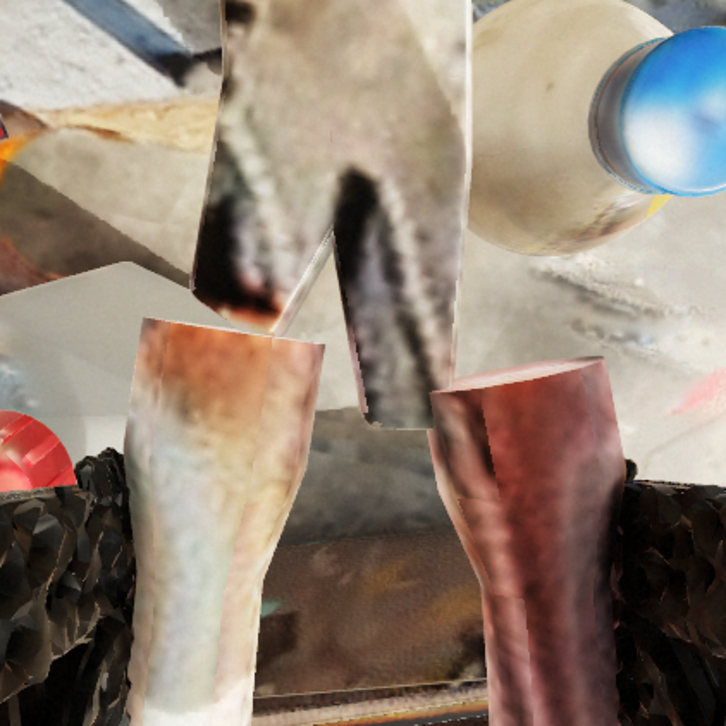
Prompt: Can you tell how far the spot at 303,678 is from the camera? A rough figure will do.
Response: Its depth is about 0.31 m.

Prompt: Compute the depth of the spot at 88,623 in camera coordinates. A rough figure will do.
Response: Close to 0.06 m.

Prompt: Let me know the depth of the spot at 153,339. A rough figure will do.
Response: 0.07 m from the camera.

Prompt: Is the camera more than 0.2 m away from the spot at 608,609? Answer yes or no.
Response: No.

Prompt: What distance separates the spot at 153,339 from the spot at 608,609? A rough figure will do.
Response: That's roughly 0.05 m.

